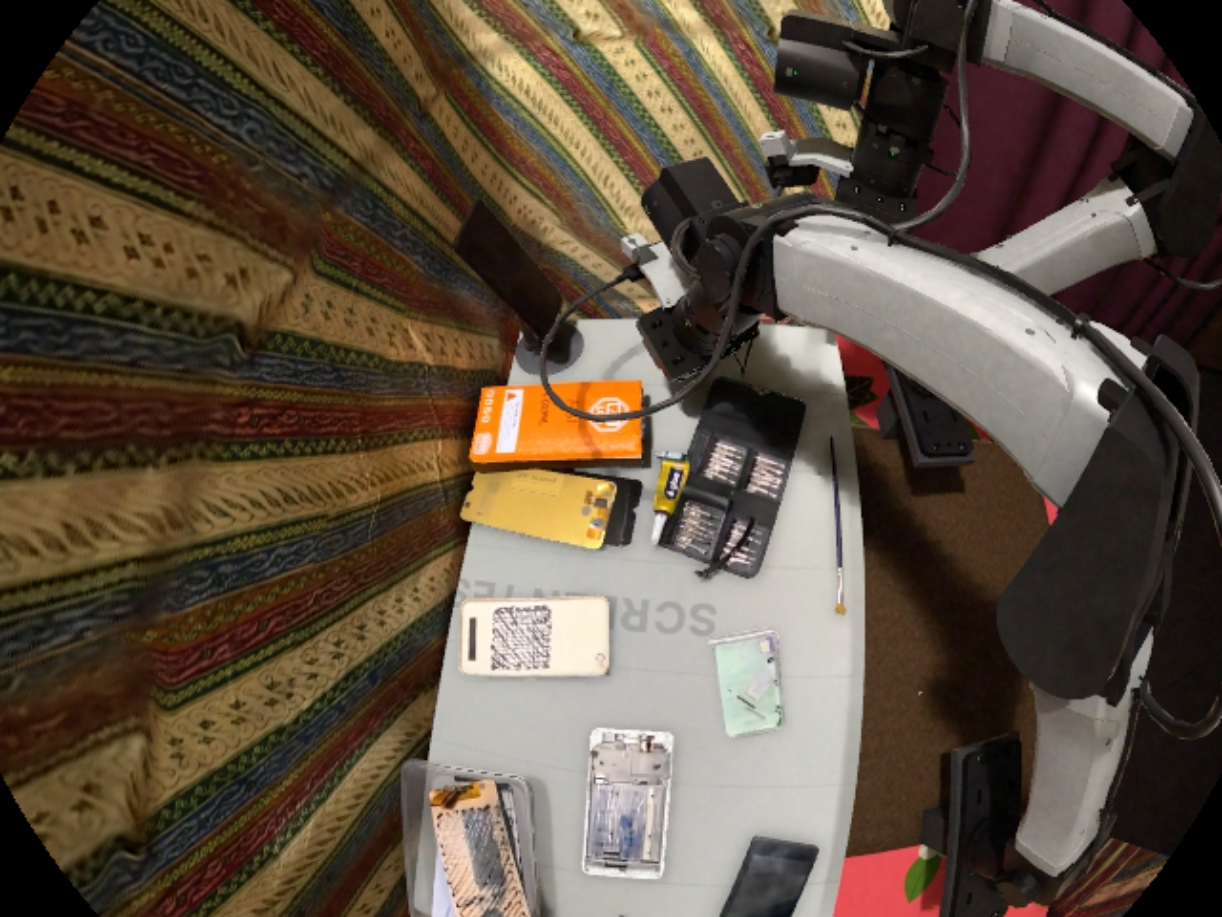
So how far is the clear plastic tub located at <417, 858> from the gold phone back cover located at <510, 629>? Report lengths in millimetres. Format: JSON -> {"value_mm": 236}
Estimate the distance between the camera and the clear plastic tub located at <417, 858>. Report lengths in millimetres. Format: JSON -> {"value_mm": 278}
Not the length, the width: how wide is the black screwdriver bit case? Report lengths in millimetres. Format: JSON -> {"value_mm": 95}
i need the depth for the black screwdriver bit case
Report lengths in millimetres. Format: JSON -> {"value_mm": 443}
